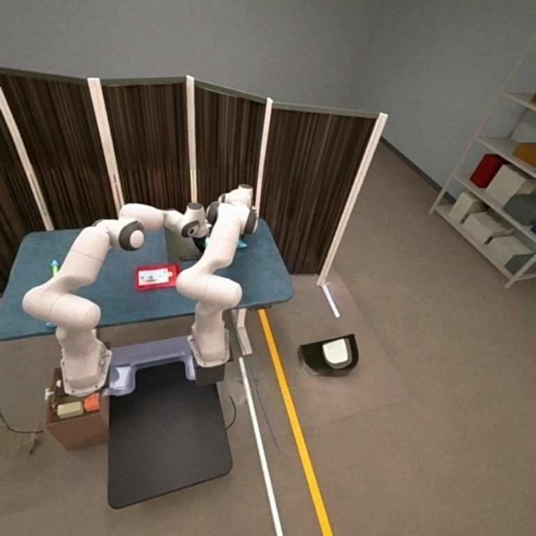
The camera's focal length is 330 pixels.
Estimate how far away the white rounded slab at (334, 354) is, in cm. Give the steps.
Real span ≈ 20.3 cm
Edges: (323, 357), (351, 351)
Apparent span = √((351 − 323)² + (357 − 351)²) = 29 px
Depth = focal length × real span ÷ apparent span = 330 × 20.3 ÷ 29 = 231.0 cm
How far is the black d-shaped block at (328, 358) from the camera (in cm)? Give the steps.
Real span ≈ 41.5 cm
Edges: (300, 365), (358, 352)
Apparent span = √((358 − 300)² + (365 − 352)²) = 59 px
Depth = focal length × real span ÷ apparent span = 330 × 41.5 ÷ 59 = 232.1 cm
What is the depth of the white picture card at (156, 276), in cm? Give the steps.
Real span ≈ 14.4 cm
Edges: (139, 278), (168, 275)
Apparent span = √((168 − 139)² + (278 − 275)²) = 29 px
Depth = focal length × real span ÷ apparent span = 330 × 14.4 ÷ 29 = 163.9 cm
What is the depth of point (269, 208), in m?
2.226
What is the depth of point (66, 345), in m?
1.168
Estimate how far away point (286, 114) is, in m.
1.777
